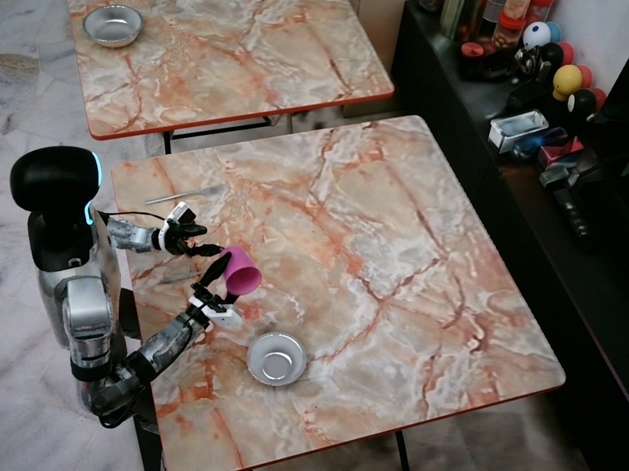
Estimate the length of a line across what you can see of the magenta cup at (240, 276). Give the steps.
True size ~ 10.2 cm
Edge pixels: (221, 251), (251, 291)
Apparent size = sqrt((251 - 221)**2 + (291 - 251)**2) = 50 px
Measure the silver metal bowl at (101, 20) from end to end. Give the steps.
True size ~ 17.5 cm
Edge pixels: (82, 25), (142, 25)
Apparent size = 142 - 82 = 60 px
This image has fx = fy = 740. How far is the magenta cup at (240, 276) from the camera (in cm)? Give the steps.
Distance = focal length * true size / apparent size = 740 * 10.2 / 50 = 151.0 cm
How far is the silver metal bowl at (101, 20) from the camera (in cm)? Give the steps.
Distance = focal length * true size / apparent size = 740 * 17.5 / 60 = 215.8 cm
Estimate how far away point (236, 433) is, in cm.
149.4
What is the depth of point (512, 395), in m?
1.595
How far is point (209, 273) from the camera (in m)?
1.441
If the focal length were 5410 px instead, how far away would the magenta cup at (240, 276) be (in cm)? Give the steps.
Distance = focal length * true size / apparent size = 5410 * 10.2 / 50 = 1103.6 cm
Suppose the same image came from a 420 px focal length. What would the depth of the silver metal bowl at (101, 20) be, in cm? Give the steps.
Distance = focal length * true size / apparent size = 420 * 17.5 / 60 = 122.5 cm
